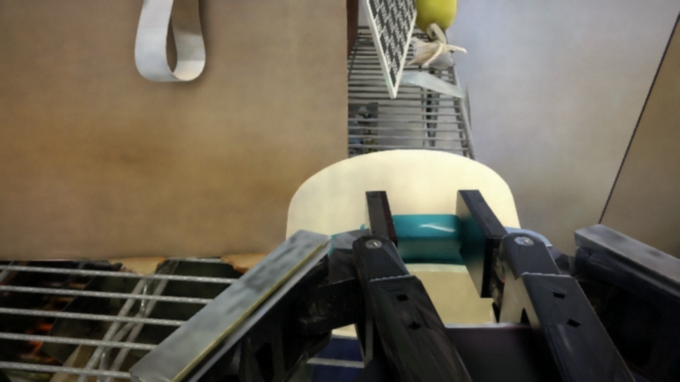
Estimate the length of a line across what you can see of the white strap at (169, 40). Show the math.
Actual size ≈ 4.5 cm
Opposite edges: (135, 40), (203, 40)
Size in pixels = 203 - 135 = 68 px
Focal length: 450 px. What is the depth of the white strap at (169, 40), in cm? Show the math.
Depth = focal length * actual size / size in pixels = 450 * 4.5 / 68 = 29.8 cm
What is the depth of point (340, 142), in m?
0.325
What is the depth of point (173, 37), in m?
0.311
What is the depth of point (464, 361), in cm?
8.8
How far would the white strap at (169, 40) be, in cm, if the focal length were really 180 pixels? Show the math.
Depth = focal length * actual size / size in pixels = 180 * 4.5 / 68 = 11.9 cm
